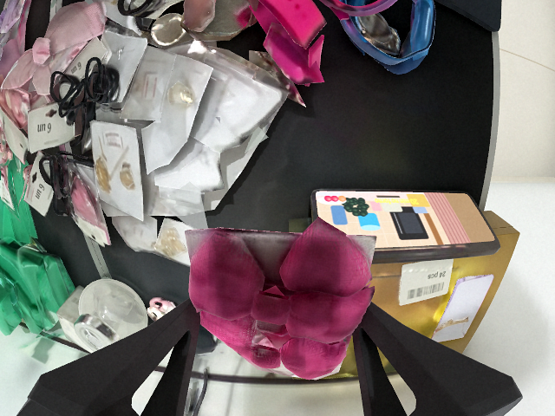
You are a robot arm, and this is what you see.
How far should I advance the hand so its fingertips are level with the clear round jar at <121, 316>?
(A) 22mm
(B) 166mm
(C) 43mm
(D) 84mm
(D)

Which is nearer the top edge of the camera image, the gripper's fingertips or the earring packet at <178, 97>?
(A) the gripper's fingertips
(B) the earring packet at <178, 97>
(B)

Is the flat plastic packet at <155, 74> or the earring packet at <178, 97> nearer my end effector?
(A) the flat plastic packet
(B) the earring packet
(B)

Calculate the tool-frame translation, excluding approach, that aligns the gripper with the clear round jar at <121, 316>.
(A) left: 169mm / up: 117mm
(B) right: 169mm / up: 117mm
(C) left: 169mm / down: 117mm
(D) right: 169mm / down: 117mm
(C)

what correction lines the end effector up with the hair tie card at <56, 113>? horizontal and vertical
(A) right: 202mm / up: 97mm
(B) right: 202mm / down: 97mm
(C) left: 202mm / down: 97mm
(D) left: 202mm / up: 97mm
(D)

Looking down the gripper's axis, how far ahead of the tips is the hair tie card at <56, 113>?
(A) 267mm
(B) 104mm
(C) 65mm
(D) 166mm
(B)

